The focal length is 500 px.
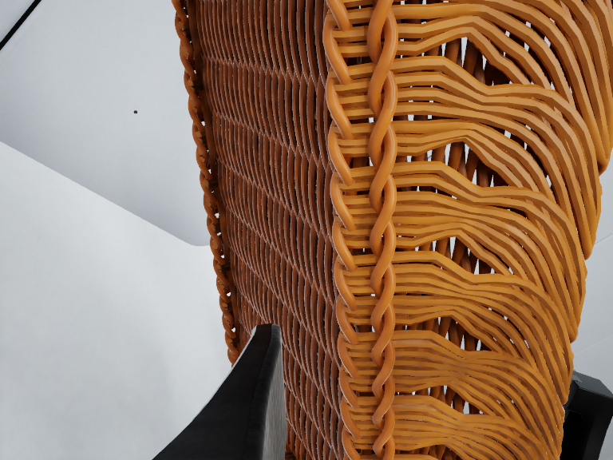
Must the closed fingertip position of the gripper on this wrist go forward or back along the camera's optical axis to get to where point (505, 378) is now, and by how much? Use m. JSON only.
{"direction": "forward", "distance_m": 0.027}

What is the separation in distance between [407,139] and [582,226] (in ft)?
0.174

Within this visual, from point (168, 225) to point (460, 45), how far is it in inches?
19.65

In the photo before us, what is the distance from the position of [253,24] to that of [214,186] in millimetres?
97

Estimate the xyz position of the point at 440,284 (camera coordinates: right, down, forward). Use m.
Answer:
(0.036, 0.014, 0.133)

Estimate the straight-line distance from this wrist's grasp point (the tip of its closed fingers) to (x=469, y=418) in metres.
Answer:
0.045

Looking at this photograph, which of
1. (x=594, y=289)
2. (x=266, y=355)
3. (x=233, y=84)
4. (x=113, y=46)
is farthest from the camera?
(x=594, y=289)

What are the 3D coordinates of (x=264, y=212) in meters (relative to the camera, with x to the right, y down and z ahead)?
(-0.017, -0.007, 0.201)

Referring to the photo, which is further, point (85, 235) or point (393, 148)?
point (85, 235)

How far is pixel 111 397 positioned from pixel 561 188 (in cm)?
32.8

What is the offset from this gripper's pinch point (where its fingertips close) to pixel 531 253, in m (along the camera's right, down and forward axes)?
(0.015, -0.021, 0.011)

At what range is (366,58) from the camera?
0.112m

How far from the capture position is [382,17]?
4.04 inches

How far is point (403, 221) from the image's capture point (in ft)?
0.412

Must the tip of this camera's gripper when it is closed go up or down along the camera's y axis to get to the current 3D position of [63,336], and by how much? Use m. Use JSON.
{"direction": "down", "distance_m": 0.047}

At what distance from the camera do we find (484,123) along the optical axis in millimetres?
117

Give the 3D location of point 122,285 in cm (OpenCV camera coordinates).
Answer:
(-15.6, 4.7, 42.8)

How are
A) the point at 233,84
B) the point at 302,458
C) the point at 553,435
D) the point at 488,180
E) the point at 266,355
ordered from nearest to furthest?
the point at 266,355 < the point at 488,180 < the point at 553,435 < the point at 233,84 < the point at 302,458

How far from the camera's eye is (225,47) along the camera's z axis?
195 millimetres

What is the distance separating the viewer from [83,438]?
31.7cm

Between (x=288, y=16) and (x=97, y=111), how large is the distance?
0.371 meters

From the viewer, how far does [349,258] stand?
12.8 centimetres

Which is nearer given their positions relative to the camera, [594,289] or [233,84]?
[233,84]

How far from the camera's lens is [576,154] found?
0.396 ft

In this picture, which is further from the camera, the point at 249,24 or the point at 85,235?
the point at 85,235

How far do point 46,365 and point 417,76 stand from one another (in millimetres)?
314

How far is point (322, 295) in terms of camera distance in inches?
6.70
